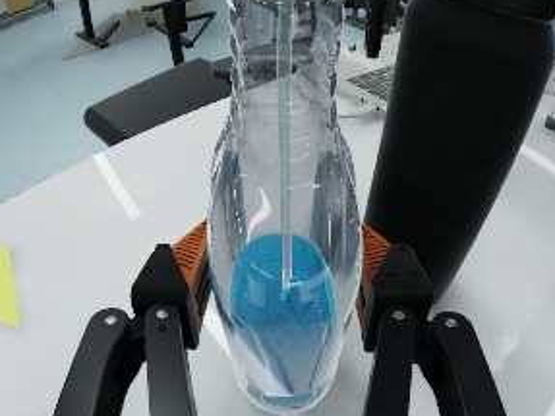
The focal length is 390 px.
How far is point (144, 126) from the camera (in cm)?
92.1
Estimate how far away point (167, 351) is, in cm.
10.9
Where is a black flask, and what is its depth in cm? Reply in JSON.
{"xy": [488, 57], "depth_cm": 13.4}
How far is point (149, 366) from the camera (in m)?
0.103
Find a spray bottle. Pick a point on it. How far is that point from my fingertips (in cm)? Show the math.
Where the fingertips would meet: pixel (282, 234), depth ~ 20.0 cm
Spray bottle: pixel (291, 260), depth ~ 11.9 cm
Ahead = object depth - fingertip depth = 11.9 - 20.0 = -8.1 cm
Right of the fingertips ~ 0.8 cm
Down from the fingertips ~ 0.2 cm
Total distance = sqrt(ahead**2 + right**2 + down**2) = sqrt((-8.1)**2 + 0.8**2 + 0.2**2) = 8.1 cm
